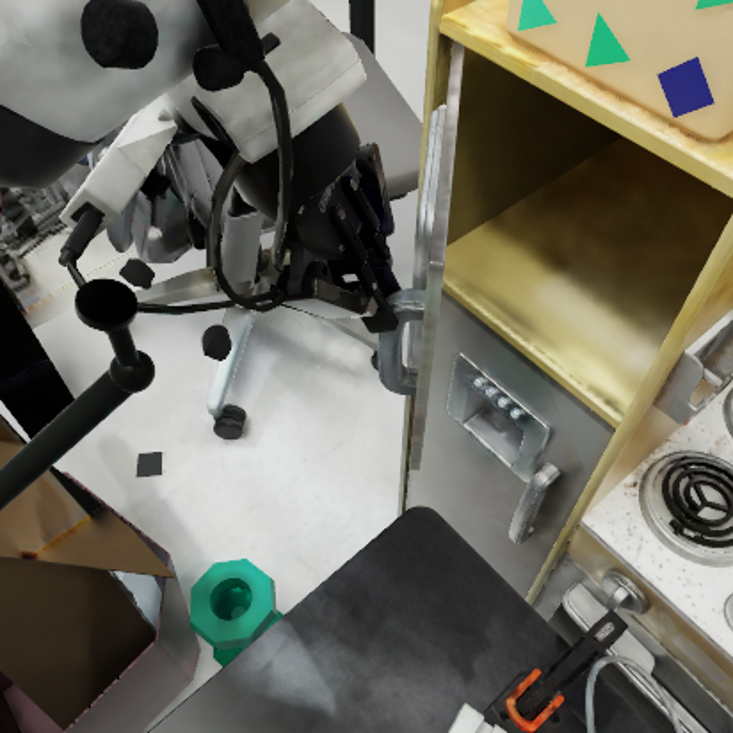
Question: which is nearer, the door @ (427,246) or the spot at (246,623)
Answer: The door @ (427,246)

Question: Can you tell how much farther the camera is from the spot at (312,543) than from the spot at (563,47)? (Unit: cm)
Answer: 87 cm

Question: Please compare the spot at (724,349) and the spot at (568,73) and say which is nearer to the camera.
Answer: The spot at (568,73)

Question: How far would I have to move to get from the spot at (312,543) to the door @ (427,246) in a straight line? (Unit: cm)
Answer: 97 cm

